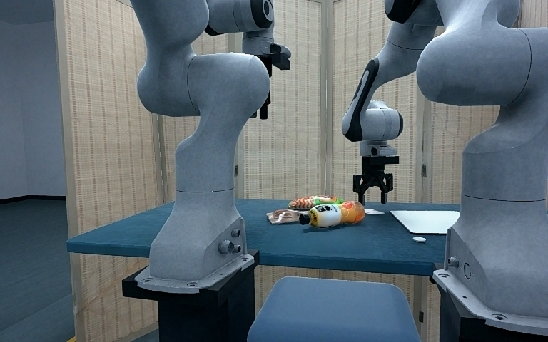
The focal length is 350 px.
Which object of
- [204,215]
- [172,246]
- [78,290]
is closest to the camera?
[172,246]

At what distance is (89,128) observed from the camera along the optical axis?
1518 millimetres

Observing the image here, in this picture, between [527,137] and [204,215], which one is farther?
[204,215]

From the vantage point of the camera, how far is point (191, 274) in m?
0.556

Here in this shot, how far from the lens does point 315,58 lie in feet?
5.625

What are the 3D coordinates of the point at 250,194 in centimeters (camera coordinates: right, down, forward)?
(-10.4, 10.7, 158.3)

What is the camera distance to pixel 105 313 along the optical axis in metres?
1.592

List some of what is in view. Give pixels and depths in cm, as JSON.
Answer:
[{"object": "white board", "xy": [442, 219], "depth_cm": 106.3}, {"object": "drink bottle", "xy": [357, 214], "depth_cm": 102.1}, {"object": "brown spout pouch", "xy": [273, 216], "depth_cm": 106.5}]

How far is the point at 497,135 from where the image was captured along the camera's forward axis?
507mm

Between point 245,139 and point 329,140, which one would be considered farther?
point 329,140

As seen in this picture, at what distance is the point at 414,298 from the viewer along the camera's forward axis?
149.9cm

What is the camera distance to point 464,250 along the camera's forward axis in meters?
0.518

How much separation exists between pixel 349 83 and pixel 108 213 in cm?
126.5

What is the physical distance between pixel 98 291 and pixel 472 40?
5.472 ft

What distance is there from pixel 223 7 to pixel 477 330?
802 millimetres

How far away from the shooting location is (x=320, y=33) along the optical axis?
1724 millimetres

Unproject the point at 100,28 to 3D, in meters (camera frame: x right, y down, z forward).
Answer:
(-0.771, -0.635, 1.565)

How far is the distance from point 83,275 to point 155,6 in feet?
4.505
